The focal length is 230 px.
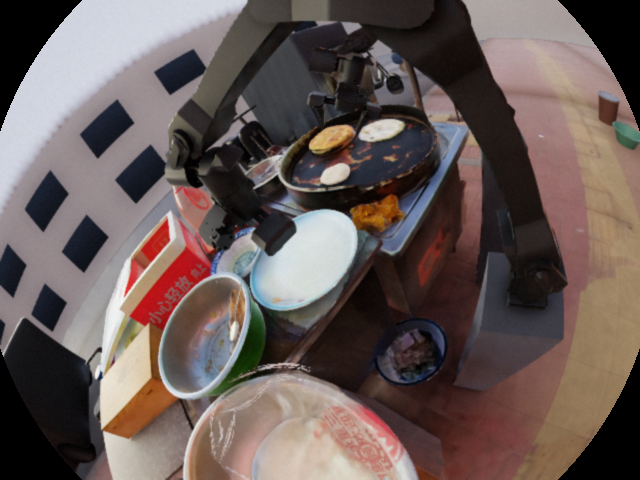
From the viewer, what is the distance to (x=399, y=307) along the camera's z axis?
2.824 feet

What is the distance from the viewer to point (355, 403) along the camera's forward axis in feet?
0.74

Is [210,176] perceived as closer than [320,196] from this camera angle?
Yes

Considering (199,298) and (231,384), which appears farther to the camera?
(199,298)

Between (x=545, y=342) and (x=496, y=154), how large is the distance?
294mm

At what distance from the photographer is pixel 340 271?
1.416 ft

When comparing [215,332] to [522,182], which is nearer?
[522,182]

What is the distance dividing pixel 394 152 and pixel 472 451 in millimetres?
1119

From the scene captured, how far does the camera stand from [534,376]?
1.730 feet

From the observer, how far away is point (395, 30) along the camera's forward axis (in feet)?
0.28

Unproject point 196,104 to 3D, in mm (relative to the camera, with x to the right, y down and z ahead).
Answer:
(-126, -138, 186)

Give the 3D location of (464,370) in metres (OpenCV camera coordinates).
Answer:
(0.377, 0.341, 0.459)

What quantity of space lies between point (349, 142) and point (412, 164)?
0.994 ft

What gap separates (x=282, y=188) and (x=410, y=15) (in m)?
0.83

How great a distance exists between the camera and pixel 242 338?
312 mm

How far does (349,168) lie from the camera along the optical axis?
66.6 cm

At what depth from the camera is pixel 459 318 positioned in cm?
88.8
